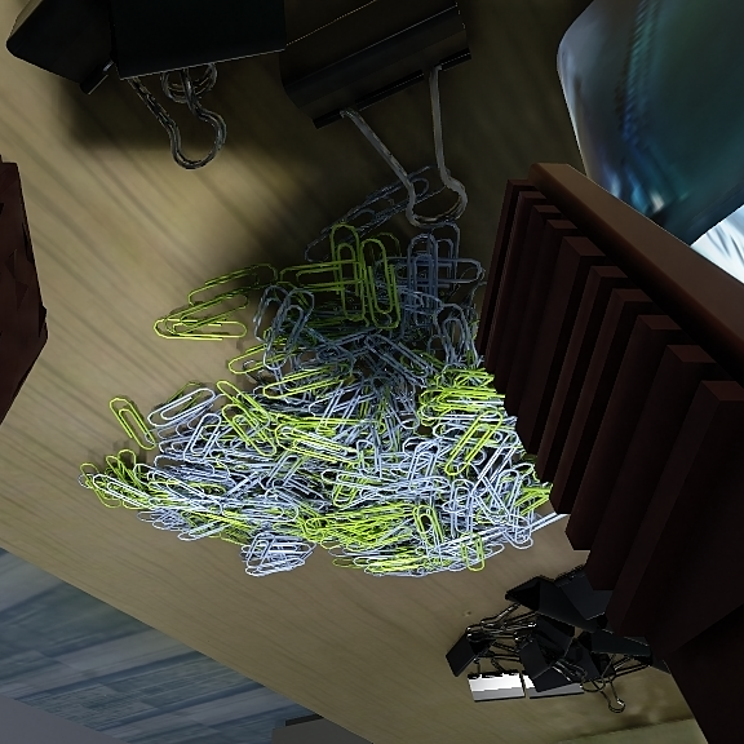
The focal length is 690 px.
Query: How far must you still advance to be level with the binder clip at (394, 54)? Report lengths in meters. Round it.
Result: Roughly 0.10 meters ahead of the tips.
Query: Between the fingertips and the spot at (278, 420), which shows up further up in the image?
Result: The fingertips are further up in the image.
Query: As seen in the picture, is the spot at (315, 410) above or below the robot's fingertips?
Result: The spot at (315, 410) appears below the robot's fingertips in the picture.
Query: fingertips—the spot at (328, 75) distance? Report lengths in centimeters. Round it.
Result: It's 10 centimeters.
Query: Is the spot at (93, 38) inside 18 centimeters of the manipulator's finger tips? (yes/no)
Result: yes
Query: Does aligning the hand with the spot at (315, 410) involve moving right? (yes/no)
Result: yes
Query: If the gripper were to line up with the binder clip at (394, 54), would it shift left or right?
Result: Right, no doubt.
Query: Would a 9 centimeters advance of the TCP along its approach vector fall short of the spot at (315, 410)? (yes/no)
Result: yes
